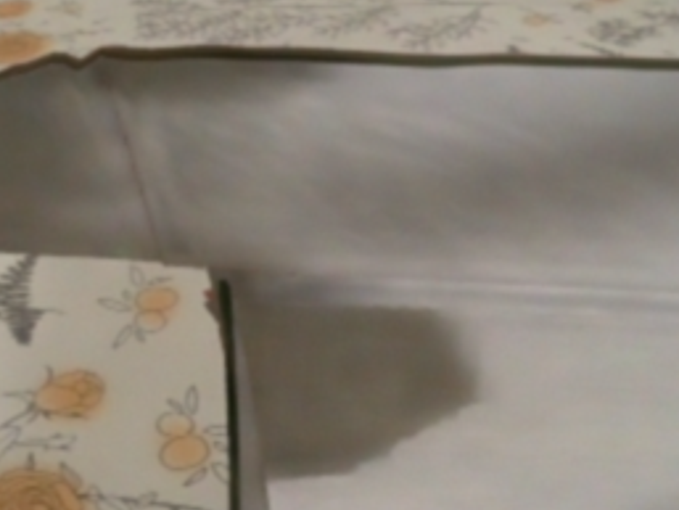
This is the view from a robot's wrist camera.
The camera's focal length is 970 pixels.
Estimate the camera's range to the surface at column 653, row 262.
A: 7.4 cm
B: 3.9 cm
A
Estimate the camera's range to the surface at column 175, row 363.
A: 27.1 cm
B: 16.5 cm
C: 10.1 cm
A
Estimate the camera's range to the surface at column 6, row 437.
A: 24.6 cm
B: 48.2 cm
A
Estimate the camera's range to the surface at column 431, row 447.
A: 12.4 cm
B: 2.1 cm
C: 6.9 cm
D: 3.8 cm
A
